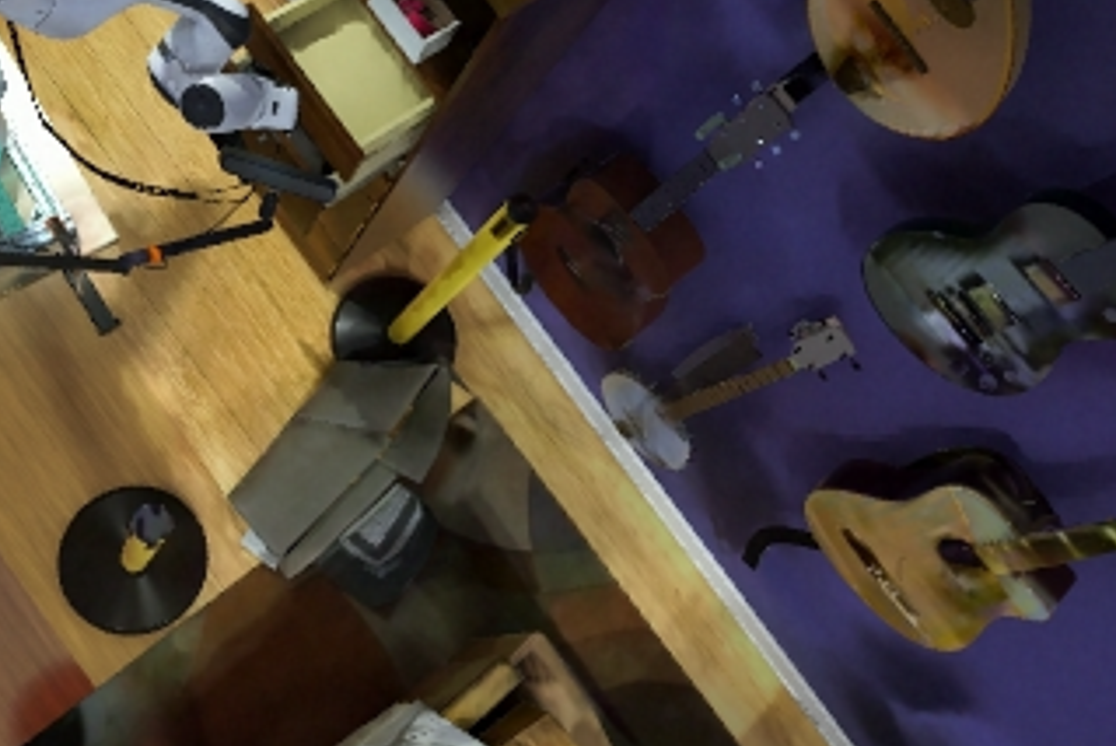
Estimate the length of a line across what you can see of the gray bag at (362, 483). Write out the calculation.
Real size ≈ 67.1 cm
Edge pixels: (288, 577), (454, 369)
Apparent size = √((454 − 288)² + (577 − 369)²) = 266 px
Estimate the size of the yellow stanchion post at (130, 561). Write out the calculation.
Real size ≈ 36.5 cm
Edge pixels: (77, 615), (188, 504)
Apparent size = √((188 − 77)² + (615 − 504)²) = 157 px
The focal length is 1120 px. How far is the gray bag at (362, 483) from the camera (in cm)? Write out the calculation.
Distance = focal length × real size ÷ apparent size = 1120 × 67.1 ÷ 266 = 282.5 cm
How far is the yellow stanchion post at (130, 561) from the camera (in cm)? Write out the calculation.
Distance = focal length × real size ÷ apparent size = 1120 × 36.5 ÷ 157 = 260.4 cm
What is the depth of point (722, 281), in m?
2.37
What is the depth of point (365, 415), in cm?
286.7
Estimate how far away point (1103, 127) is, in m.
1.51
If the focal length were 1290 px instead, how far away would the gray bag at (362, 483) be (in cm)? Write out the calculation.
Distance = focal length × real size ÷ apparent size = 1290 × 67.1 ÷ 266 = 325.4 cm
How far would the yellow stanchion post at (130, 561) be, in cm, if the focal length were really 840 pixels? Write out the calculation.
Distance = focal length × real size ÷ apparent size = 840 × 36.5 ÷ 157 = 195.3 cm
